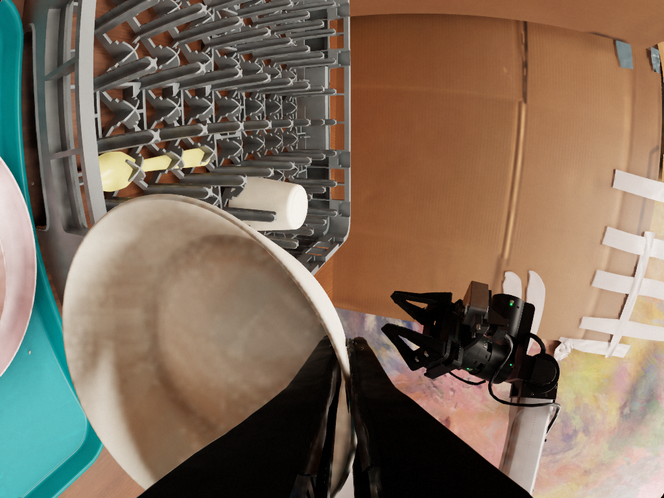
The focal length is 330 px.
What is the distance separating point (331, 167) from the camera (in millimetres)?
592

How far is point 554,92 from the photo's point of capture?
22.31 inches

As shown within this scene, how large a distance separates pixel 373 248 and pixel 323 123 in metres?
0.439

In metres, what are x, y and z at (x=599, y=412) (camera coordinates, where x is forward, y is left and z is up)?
(0.728, -0.891, -0.543)

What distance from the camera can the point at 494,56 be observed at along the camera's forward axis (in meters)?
0.592

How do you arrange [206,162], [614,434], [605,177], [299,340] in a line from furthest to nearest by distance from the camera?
1. [614,434]
2. [605,177]
3. [206,162]
4. [299,340]

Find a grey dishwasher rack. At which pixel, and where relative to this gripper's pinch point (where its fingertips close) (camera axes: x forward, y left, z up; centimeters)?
(312, 58), offset (32.7, 3.3, 31.3)

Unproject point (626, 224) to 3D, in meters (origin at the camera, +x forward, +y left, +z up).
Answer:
(0.580, -0.737, 0.063)

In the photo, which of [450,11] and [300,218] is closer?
[300,218]

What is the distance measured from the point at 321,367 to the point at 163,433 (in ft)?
0.346

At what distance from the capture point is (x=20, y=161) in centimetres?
14.7

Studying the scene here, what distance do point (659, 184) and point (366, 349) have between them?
0.942 meters

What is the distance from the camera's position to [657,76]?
1.415 feet

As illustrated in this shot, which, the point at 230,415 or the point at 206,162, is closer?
the point at 230,415

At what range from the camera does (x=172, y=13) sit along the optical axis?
200 mm

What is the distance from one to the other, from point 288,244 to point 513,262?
0.584 m

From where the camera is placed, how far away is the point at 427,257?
79.6 centimetres

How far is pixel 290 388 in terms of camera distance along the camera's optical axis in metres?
0.061
